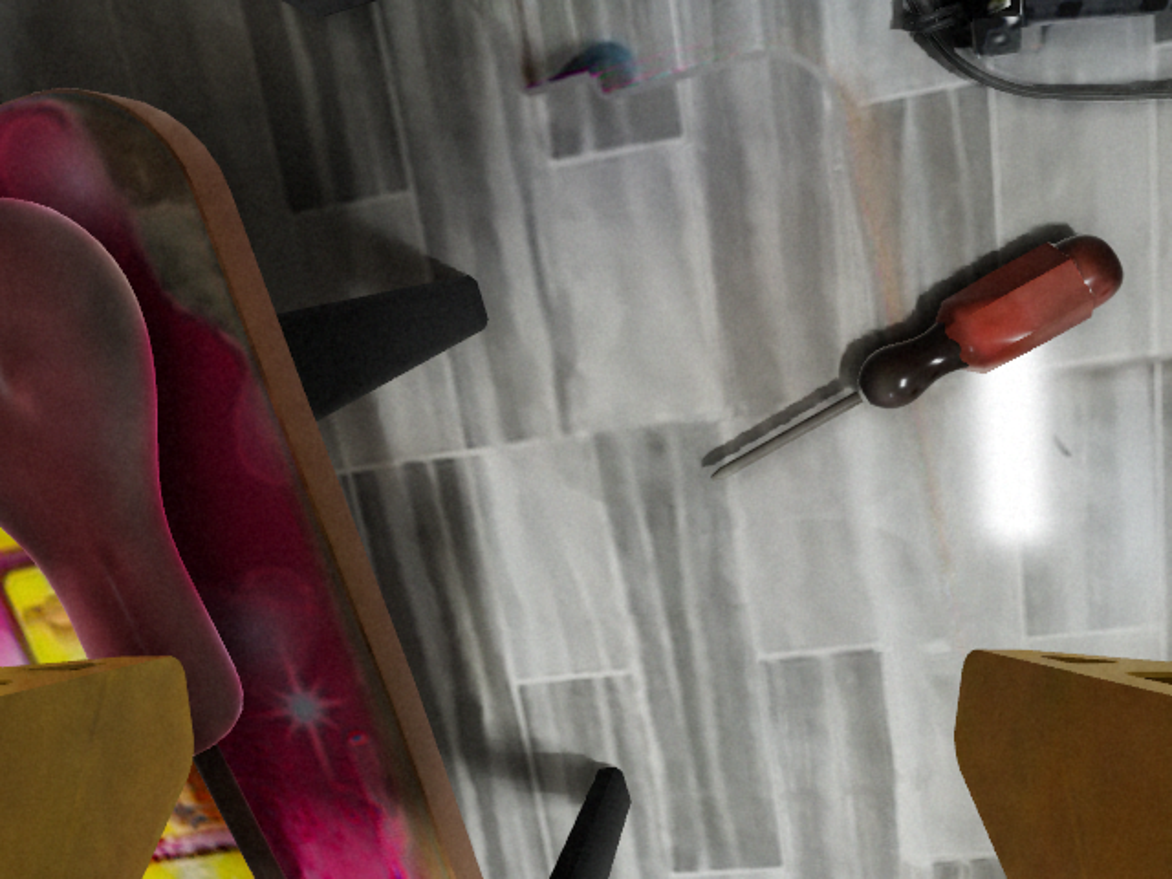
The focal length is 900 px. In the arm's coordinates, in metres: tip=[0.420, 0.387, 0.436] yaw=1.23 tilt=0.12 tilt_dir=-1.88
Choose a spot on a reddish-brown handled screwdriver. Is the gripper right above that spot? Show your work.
Reddish-brown handled screwdriver: at (1008, 317)
Spot straight below the gripper: (670, 326)
Offset right in the picture ≈ 0.148 m
Offset up in the picture ≈ 0.011 m
Picture right, in the arm's axes = (cos(yaw), sin(yaw)) = (cos(1.23), sin(1.23)) = (0.334, 0.942)
Picture up, in the arm's axes = (-sin(yaw), cos(yaw)) = (-0.942, 0.334)
Move = offset right · picture right + offset up · picture up = 0.148 · (0.334, 0.942) + 0.011 · (-0.942, 0.334) = (0.039, 0.143) m
New position = tip + move = (0.420, 0.387) + (0.039, 0.143) = (0.459, 0.530) m
Distance to move = √(0.039² + 0.143²) = 0.148 m
Lined up (within 0.02 m)? 0.148 ≥ 0.02, so no
